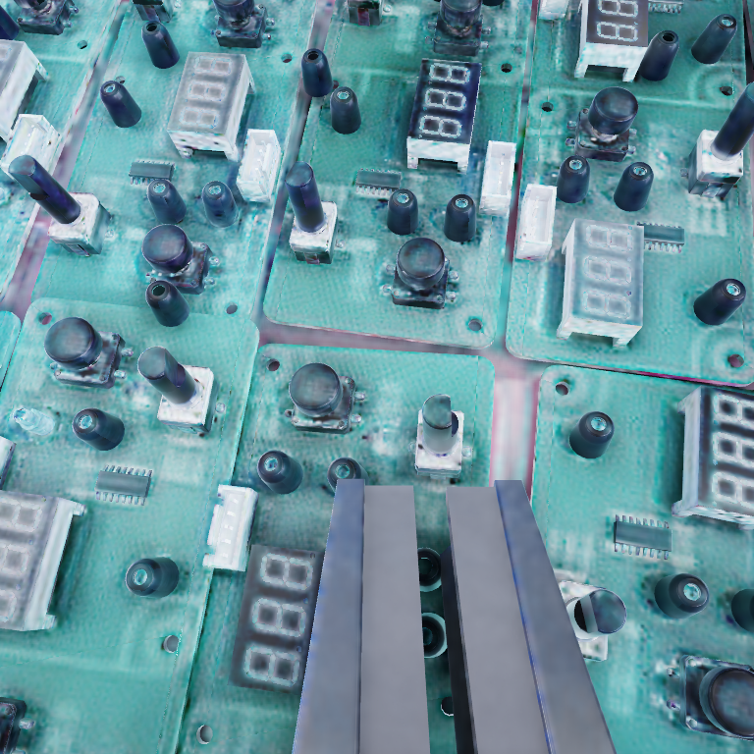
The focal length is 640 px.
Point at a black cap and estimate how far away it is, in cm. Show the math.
Location: (172, 310)
Opposite edges: (155, 280), (179, 324)
Apparent size = √((179 − 155)² + (324 − 280)²) = 50 px
Actual size ≈ 1.1 cm
Depth = focal length × actual size / apparent size = 640 × 1.1 / 50 = 14.1 cm
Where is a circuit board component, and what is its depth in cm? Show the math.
Location: (432, 190)
Opposite edges: (299, 152), (513, 176)
Apparent size = √((513 − 299)² + (176 − 152)²) = 215 px
Actual size ≈ 5.1 cm
Depth = focal length × actual size / apparent size = 640 × 5.1 / 215 = 15.2 cm
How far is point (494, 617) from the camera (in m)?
0.081
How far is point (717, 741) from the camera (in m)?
0.106
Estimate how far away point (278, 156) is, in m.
0.151
